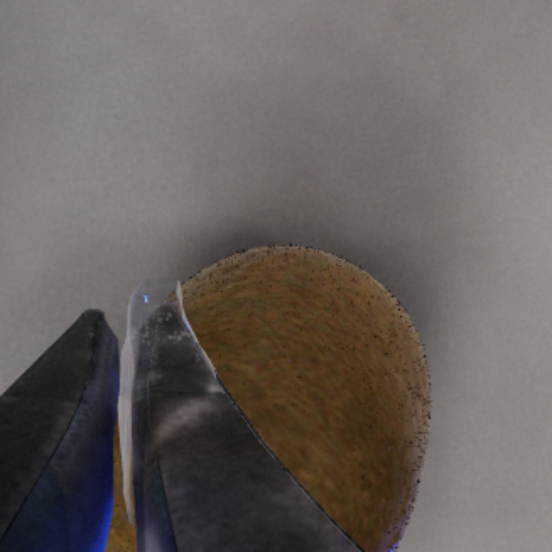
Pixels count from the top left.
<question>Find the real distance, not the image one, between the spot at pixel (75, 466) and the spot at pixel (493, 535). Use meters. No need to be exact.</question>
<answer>approx 0.14 m</answer>
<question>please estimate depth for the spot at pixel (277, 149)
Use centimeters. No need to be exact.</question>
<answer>It's roughly 19 cm from the lens.</answer>
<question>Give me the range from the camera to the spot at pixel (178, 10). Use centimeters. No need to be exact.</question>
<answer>The camera is 19 cm from the spot at pixel (178, 10).</answer>
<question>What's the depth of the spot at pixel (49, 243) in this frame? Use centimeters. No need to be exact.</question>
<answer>Looks like 19 cm.</answer>
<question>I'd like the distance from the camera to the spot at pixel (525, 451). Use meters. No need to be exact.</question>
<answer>Its depth is about 0.20 m.</answer>
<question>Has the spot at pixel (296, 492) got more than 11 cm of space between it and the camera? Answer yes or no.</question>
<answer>no</answer>
